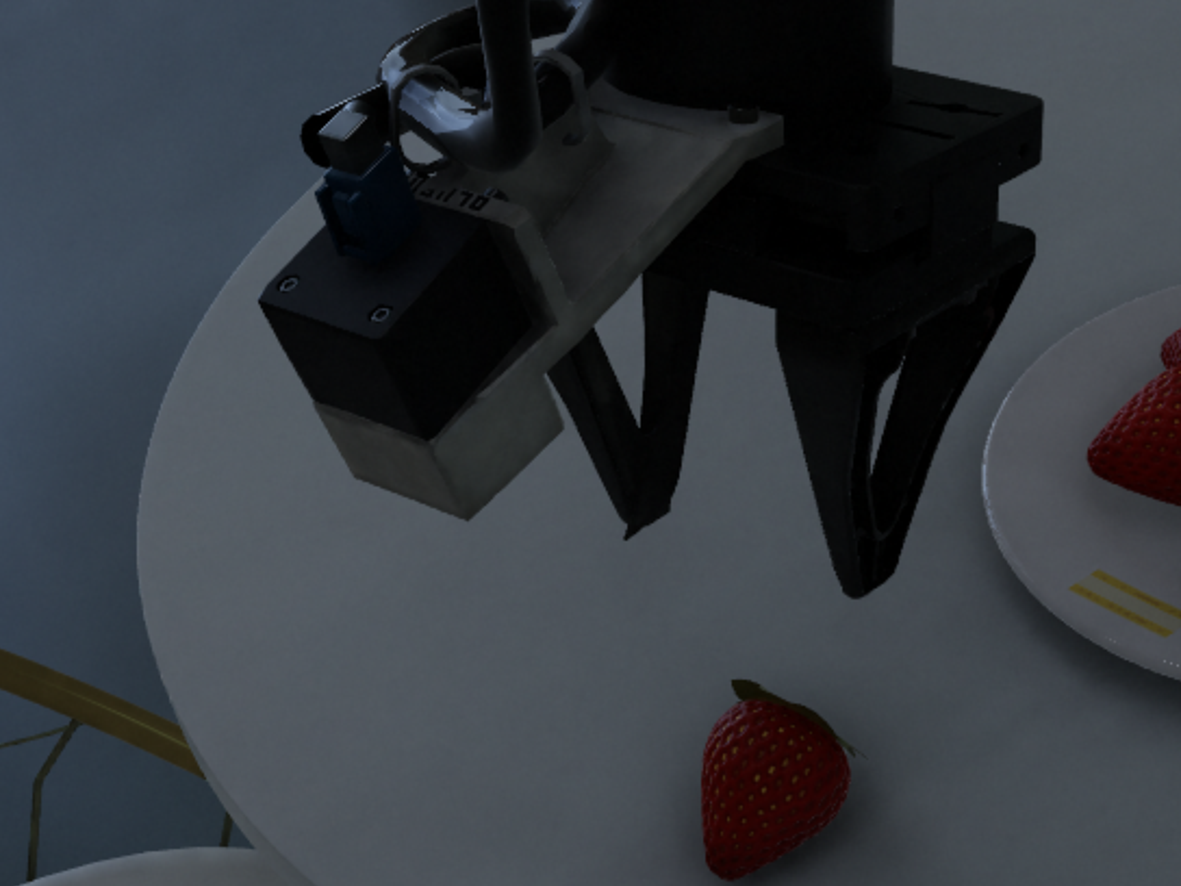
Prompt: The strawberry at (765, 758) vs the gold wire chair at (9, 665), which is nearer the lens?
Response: the strawberry

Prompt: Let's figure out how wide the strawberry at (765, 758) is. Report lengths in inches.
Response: 1.2 inches

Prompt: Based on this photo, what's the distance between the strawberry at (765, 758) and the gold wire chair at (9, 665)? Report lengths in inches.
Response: 16.1 inches

